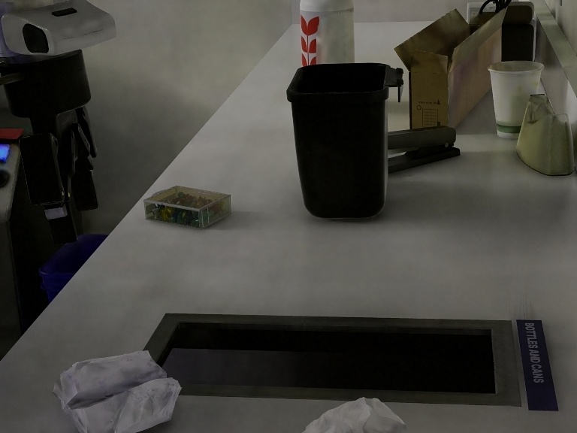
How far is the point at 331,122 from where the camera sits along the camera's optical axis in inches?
50.07

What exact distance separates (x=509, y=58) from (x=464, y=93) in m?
0.396

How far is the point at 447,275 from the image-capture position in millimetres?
1141

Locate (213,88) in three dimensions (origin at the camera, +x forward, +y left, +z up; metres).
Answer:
(2.936, 0.209, 0.359)

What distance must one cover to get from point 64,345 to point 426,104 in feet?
2.792

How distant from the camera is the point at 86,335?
1.040 metres

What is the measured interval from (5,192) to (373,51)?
3.174 ft

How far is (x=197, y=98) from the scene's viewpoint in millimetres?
2953

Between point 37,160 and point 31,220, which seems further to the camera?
point 31,220

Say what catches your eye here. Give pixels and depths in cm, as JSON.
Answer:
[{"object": "black landfill bin", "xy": [346, 119], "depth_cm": 126.8}, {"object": "tape dispenser", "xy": [542, 142], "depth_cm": 146.4}, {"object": "black stapler", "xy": [427, 144], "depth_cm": 153.5}, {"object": "brown cardboard box", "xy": [455, 61], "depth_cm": 167.4}]

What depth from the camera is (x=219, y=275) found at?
46.12 inches

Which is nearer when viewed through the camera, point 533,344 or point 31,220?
point 533,344

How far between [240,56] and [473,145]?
54.32 inches

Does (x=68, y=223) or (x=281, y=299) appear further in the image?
(x=281, y=299)

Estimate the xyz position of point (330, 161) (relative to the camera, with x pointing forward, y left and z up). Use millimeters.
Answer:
(1290, -51, 67)

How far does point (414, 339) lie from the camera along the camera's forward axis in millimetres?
1044

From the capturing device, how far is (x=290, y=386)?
1213 millimetres

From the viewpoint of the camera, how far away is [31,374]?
96.6 cm
